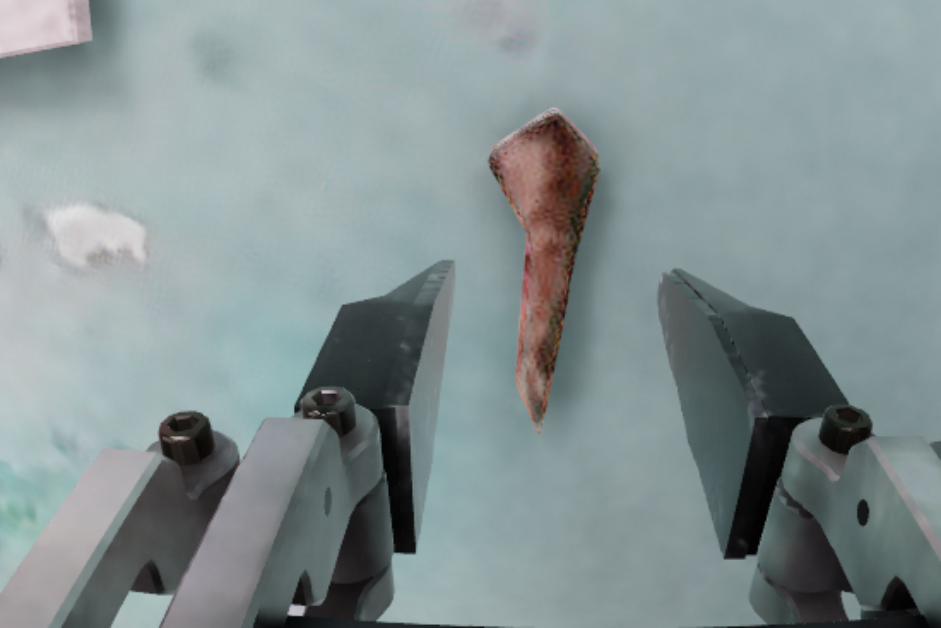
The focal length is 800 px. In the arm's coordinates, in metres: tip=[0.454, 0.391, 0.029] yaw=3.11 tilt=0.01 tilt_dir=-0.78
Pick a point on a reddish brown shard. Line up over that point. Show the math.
Reddish brown shard: pixel (563, 171)
Going straight down, the gripper lands at: (554, 242)
Offset right in the image ≈ 0.001 m
Offset up in the image ≈ 0.015 m
Image right, in the arm's axes = (cos(yaw), sin(yaw)) = (cos(3.11), sin(3.11)) = (-1.000, 0.032)
Image up, in the arm's axes = (-sin(yaw), cos(yaw)) = (-0.032, -1.000)
Move = offset right × image right + offset up × image up = 0.001 × (-1.000, 0.032) + 0.015 × (-0.032, -1.000) = (-0.001, -0.015) m
Goal = tip + move = (0.454, 0.391) + (-0.001, -0.015) = (0.453, 0.376) m
Length of the move = √((-0.001)² + (-0.015)²) = 0.015 m
Lined up before moving (within 0.02 m)? 0.015 < 0.02, so yes
